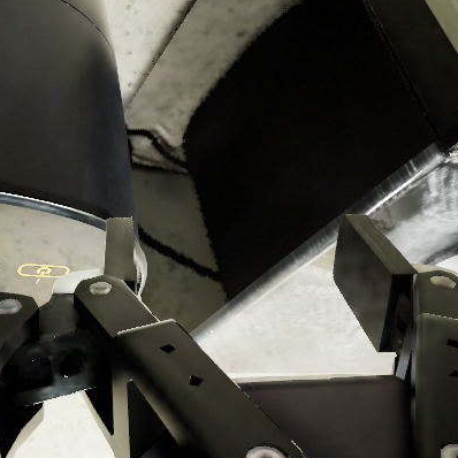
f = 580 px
1. Along the approach axis only, how far from the fingertips to point (153,158)?
A: 0.73 meters
B: 0.34 meters
C: 0.16 meters
D: 0.07 meters
B
2. side-to-side offset of point (153,158) from fingertips
A rough figure will do.
0.01 meters to the left
3. To point the jaws dead-on at point (390,84), how much should they move horizontally and vertically in the tool frame?
A: 0.10 meters to the right; 0.02 meters up
B: 0.10 meters to the left; 0.02 meters up
A
4. In gripper-forward terms, how far away is point (390,84) from the tips?
A: 0.14 meters
B: 0.26 meters
A
